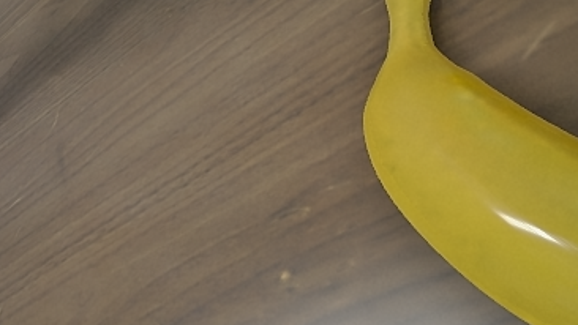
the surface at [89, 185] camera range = 0.182 meters
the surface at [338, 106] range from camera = 0.149 meters
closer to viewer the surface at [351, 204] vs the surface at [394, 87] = the surface at [394, 87]
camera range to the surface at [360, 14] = 0.154 meters
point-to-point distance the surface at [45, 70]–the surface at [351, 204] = 0.185 meters
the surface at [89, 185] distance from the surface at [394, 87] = 0.139 meters
